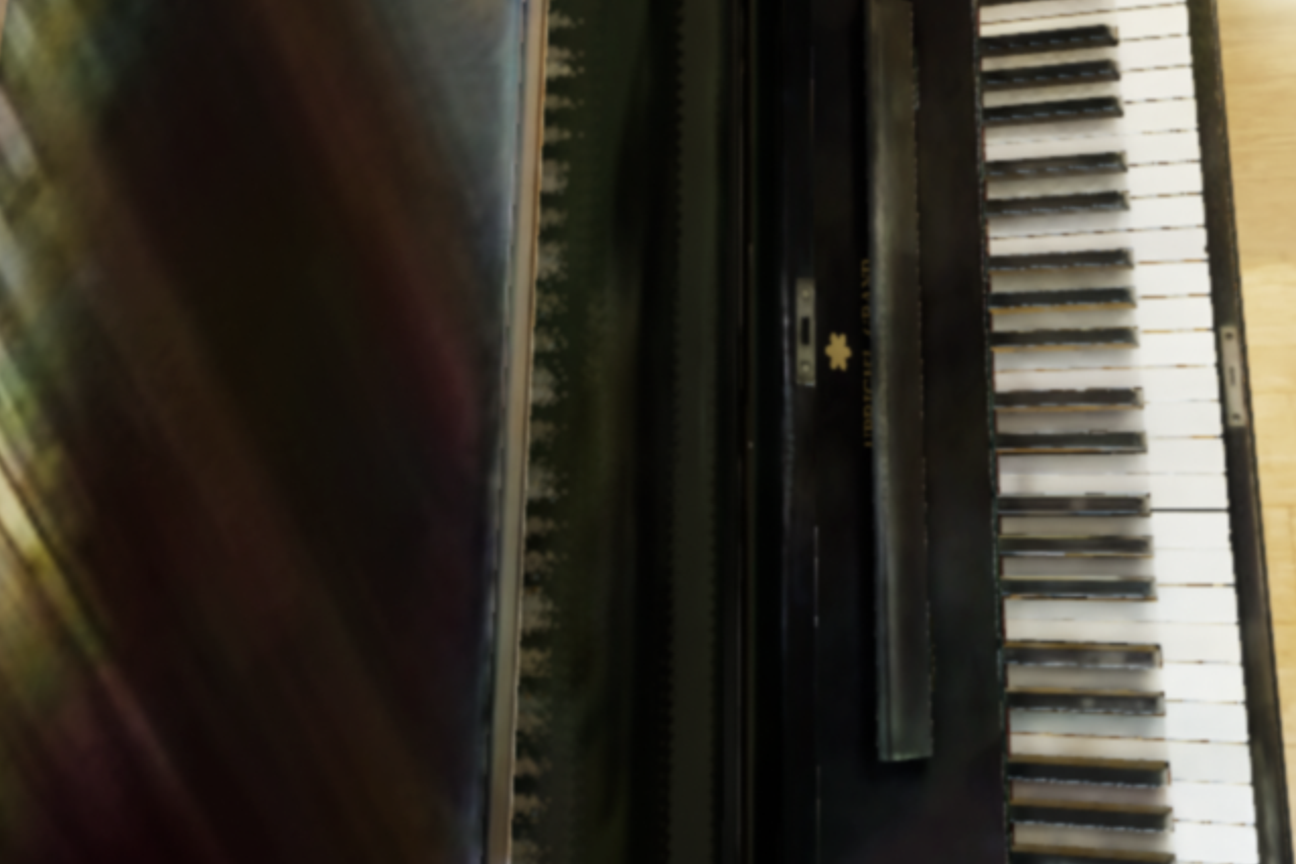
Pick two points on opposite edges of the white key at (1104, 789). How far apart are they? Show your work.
True size ~ 14.6 cm
Opposite edges: (1012, 780), (1253, 805)
Size in the image = sqrt((1253 - 1012)**2 + (805 - 780)**2) = 242 px
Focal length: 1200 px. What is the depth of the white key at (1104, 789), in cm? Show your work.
Depth = focal length * true size / size in the image = 1200 * 14.6 / 242 = 72.4 cm
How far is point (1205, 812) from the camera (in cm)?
74.6
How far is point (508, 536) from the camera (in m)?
0.307
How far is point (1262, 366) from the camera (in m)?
1.505
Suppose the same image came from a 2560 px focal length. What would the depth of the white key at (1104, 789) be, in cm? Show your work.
Depth = focal length * true size / size in the image = 2560 * 14.6 / 242 = 154.4 cm
